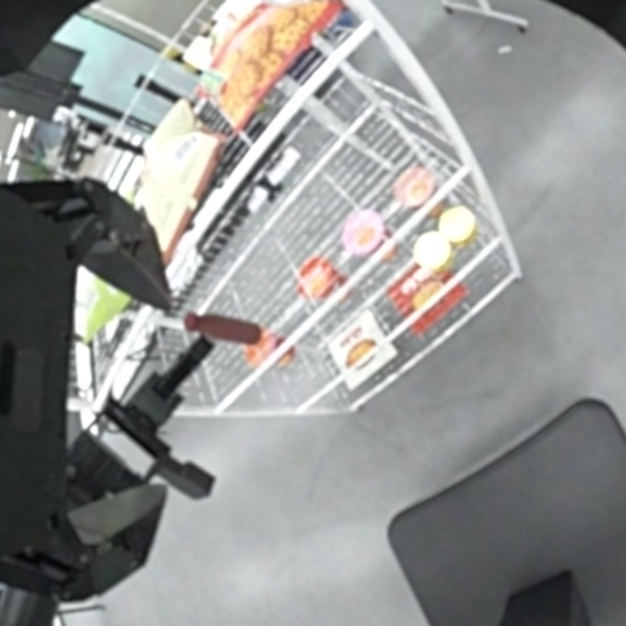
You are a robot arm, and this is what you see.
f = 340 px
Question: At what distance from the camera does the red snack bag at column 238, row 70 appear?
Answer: around 282 millimeters

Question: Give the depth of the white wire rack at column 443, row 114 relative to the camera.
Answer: around 340 millimeters

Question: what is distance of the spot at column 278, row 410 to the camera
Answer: around 837 millimeters

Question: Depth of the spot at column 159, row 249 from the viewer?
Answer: around 151 millimeters

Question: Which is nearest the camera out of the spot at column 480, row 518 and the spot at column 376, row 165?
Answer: the spot at column 480, row 518

